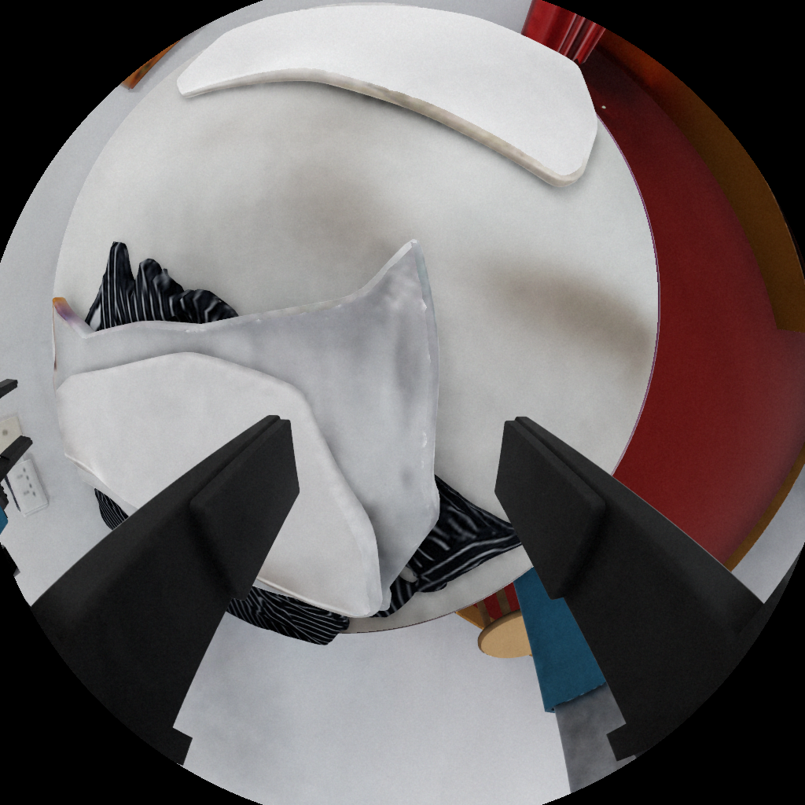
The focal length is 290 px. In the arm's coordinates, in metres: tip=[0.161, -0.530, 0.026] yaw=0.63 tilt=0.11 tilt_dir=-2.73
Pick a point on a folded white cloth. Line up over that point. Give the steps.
Folded white cloth: pixel (332, 346)
Spot straight below the gripper: (409, 408)
Offset right in the picture: about -0.035 m
Offset up in the picture: about 0.027 m
Picture right, in the arm's axes = (cos(yaw), sin(yaw)) = (cos(0.63), sin(0.63)) = (0.808, 0.589)
Picture up, in the arm's axes = (-sin(yaw), cos(yaw)) = (-0.589, 0.808)
Move = offset right * picture right + offset up * picture up = -0.035 * (0.808, 0.589) + 0.027 * (-0.589, 0.808) = (-0.044, 0.001) m
Goal = tip + move = (0.161, -0.530) + (-0.044, 0.001) = (0.117, -0.529) m
Distance to move = sqrt((-0.044)^2 + 0.001^2) = 0.044 m
Lined up before the move (within 0.02 m)? 0.044 >= 0.02, so no
